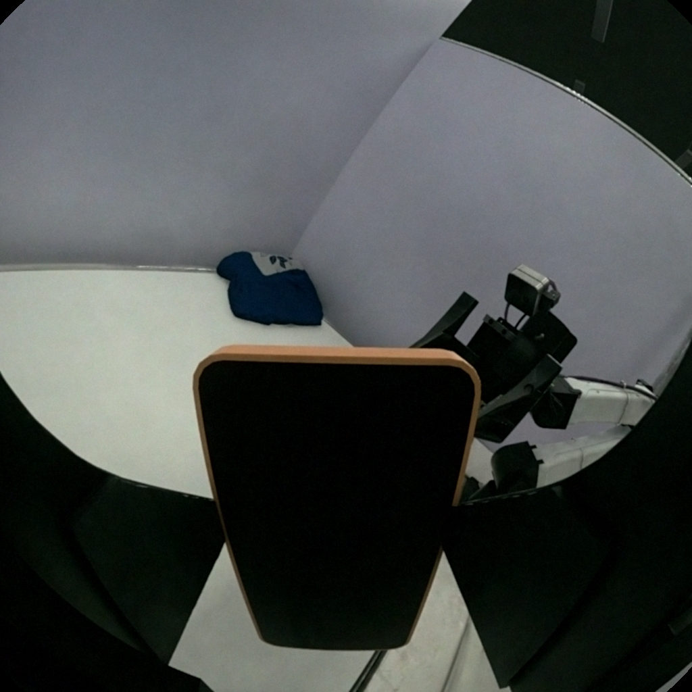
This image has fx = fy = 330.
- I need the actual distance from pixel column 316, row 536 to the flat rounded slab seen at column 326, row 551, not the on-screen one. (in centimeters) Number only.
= 0.8
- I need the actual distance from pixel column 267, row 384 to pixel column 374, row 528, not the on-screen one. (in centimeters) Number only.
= 5.6
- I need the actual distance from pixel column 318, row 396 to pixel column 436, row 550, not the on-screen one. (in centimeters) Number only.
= 7.0
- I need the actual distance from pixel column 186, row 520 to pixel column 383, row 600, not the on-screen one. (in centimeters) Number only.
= 8.5
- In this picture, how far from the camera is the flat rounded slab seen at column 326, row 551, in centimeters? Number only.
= 9.3
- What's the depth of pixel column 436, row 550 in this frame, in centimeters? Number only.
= 9.3
